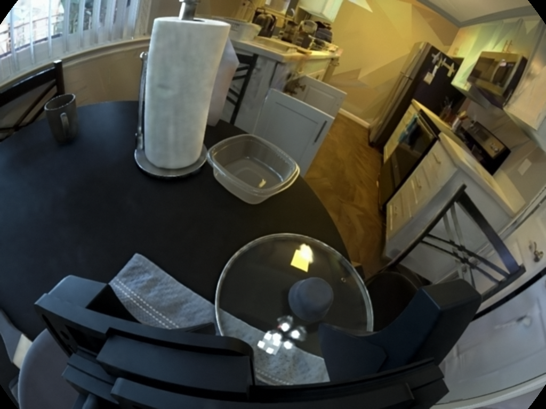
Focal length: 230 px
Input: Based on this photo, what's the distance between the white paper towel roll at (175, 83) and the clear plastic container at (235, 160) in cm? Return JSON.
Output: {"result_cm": 25.2}
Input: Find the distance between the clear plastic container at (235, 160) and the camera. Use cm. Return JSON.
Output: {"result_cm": 51.9}
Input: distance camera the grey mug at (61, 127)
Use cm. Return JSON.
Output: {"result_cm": 34.1}
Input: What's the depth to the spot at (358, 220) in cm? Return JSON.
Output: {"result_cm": 169.6}
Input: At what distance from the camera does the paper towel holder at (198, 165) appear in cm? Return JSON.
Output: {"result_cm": 44.8}
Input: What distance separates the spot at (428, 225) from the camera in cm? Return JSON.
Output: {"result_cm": 71.5}
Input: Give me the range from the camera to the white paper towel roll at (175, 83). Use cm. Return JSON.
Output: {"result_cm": 28.9}
